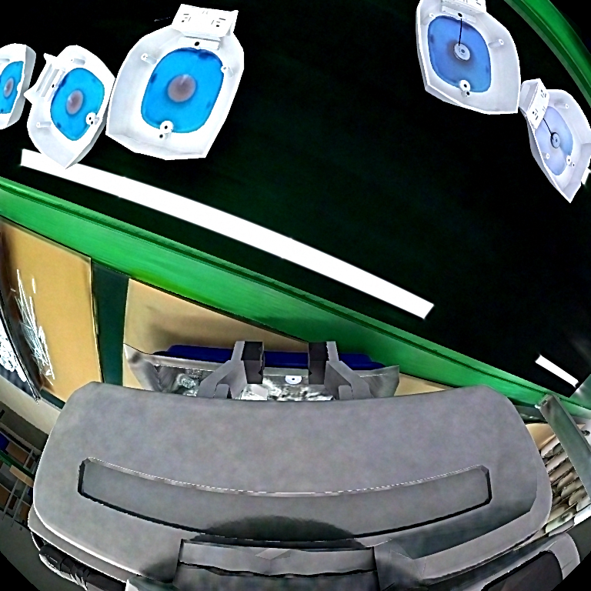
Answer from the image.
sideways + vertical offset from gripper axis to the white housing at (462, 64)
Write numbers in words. right by one hundred thirty-one millimetres, up by one hundred ninety millimetres
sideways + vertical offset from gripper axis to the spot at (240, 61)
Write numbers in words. left by twenty-nine millimetres, up by one hundred sixty-five millimetres
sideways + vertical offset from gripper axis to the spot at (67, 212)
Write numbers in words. left by two hundred three millimetres, up by seventy-eight millimetres
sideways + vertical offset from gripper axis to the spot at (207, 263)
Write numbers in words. left by sixty-five millimetres, up by nineteen millimetres
